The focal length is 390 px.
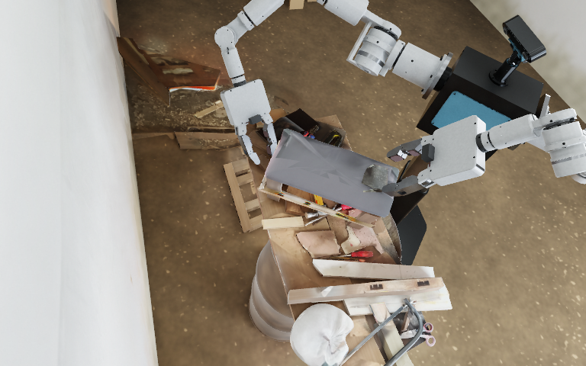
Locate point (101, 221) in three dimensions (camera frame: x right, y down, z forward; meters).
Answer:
(-0.610, 0.122, 1.243)

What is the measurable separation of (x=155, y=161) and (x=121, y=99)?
1.393 feet

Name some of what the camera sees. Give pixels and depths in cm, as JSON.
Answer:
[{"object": "long plank", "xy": [208, 142], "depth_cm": 261.9}, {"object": "mortised wooden post", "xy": [348, 293], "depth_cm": 123.2}, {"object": "wooden stool", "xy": [304, 164], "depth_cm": 119.0}, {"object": "long whitish board", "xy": [421, 271], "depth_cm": 139.1}, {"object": "white cloth", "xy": [322, 339], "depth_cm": 116.9}]

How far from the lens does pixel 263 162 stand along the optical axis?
1513mm

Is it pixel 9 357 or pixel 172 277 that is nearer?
pixel 9 357

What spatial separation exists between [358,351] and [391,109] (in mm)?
2247

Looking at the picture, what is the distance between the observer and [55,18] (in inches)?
43.98

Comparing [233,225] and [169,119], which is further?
[169,119]

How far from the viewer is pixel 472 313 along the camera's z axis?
233.9 cm

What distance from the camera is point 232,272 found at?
2240 mm

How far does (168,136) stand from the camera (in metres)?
2.64

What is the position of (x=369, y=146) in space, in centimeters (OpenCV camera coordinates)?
(56.1, -26.5, 286.0)

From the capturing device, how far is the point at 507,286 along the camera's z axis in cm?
246.6

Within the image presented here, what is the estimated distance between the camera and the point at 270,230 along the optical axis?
138.7 centimetres

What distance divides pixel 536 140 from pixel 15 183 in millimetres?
1445

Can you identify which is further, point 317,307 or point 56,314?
point 317,307

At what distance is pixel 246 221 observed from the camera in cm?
234.2

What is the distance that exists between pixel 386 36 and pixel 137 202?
5.446ft
